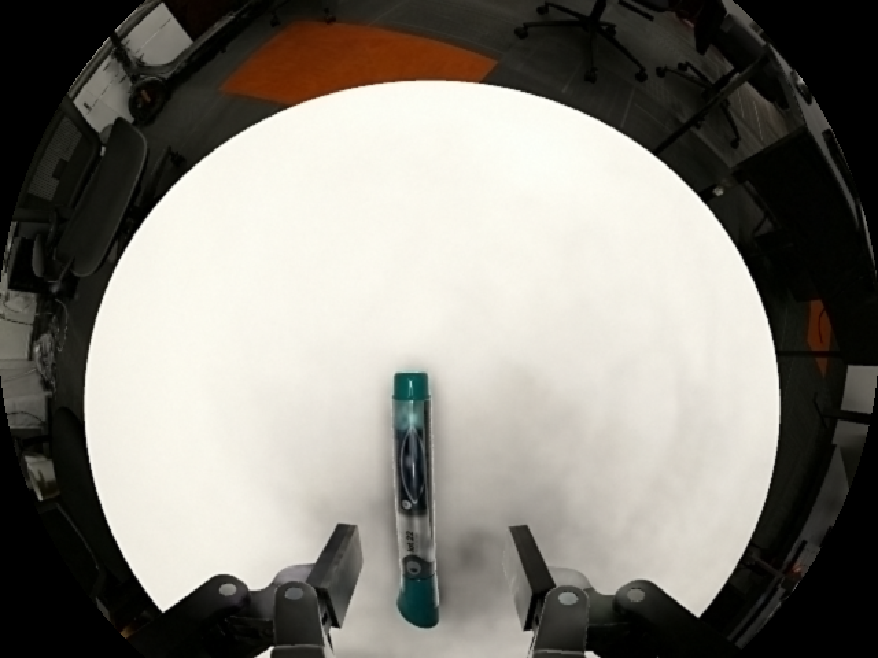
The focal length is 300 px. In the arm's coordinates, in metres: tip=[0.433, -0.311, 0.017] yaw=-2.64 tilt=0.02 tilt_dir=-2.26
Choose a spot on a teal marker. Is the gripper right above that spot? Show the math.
Teal marker: pixel (416, 403)
Spot straight below the gripper: (432, 529)
Error right in the image ≈ -0.006 m
Error up in the image ≈ 0.058 m
Image right, in the arm's axes = (cos(yaw), sin(yaw)) = (cos(-2.64), sin(-2.64)) = (-0.877, -0.481)
Image up, in the arm's axes = (-sin(yaw), cos(yaw)) = (0.481, -0.877)
Move = error right × image right + error up × image up = -0.006 × (-0.877, -0.481) + 0.058 × (0.481, -0.877) = (0.033, -0.048) m
Goal = tip + move = (0.433, -0.311) + (0.033, -0.048) = (0.466, -0.359) m
Length of the move = √(0.033² + (-0.048)²) = 0.058 m
Lined up (within 0.02 m)? 0.058 ≥ 0.02, so no
